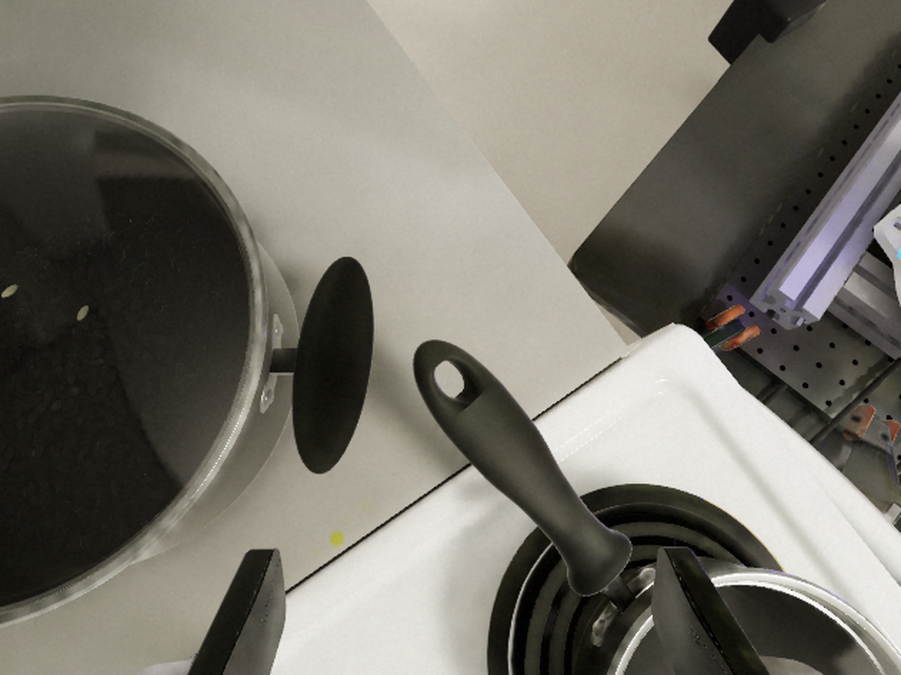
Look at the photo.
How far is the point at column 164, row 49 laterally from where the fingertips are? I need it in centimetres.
For the point at column 164, row 49: 21.0 centimetres left.

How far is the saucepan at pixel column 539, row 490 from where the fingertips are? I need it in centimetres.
10.3 centimetres.

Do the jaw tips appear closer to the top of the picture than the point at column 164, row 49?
Nope.

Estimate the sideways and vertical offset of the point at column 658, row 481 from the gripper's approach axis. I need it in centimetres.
It's 12.9 centimetres right and 10.3 centimetres down.

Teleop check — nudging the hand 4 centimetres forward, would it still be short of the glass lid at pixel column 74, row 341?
Yep

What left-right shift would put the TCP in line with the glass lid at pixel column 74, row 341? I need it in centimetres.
About 14.9 centimetres left, I think.

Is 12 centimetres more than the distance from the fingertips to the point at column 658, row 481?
Nope

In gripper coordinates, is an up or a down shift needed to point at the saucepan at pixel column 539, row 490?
It's down.

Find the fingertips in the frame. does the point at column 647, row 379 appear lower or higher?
In the frame, the point at column 647, row 379 appears higher than the fingertips.

